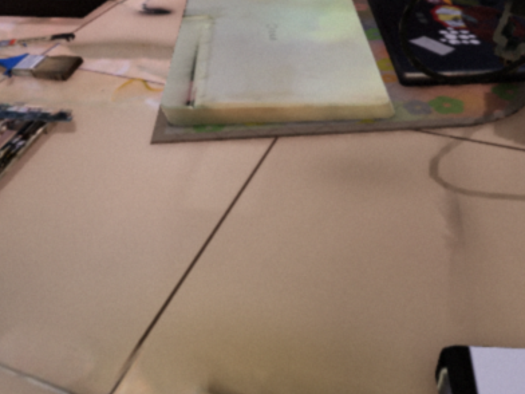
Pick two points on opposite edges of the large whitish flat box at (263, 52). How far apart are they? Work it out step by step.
Physical size ≈ 24.8 cm
Edges: (173, 56), (370, 49)
Apparent size = √((370 − 173)² + (56 − 49)²) = 197 px
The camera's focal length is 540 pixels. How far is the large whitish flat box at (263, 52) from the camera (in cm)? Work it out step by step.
Distance from the camera = focal length × physical size / apparent size = 540 × 24.8 / 197 = 68.0 cm
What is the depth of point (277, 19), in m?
0.756
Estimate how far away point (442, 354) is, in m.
0.333
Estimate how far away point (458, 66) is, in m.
0.621
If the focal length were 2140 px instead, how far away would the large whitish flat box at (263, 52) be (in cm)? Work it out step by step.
Distance from the camera = focal length × physical size / apparent size = 2140 × 24.8 / 197 = 269.4 cm
